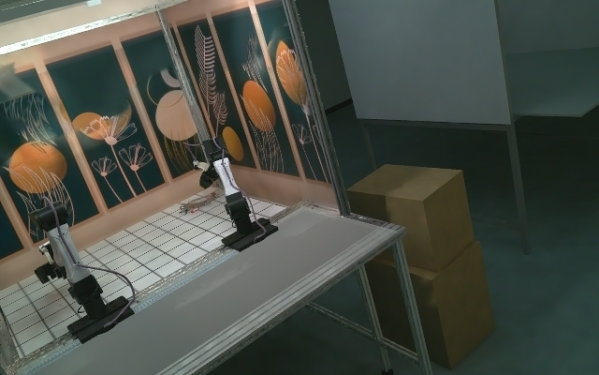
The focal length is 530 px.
pixel (7, 79) depth (from camera): 222 cm.
shallower of pixel (262, 337) and pixel (121, 249): Pixel (121, 249).
farthest of pixel (280, 370) and pixel (454, 313): Pixel (280, 370).
pixel (66, 65) camera depth: 235 cm.
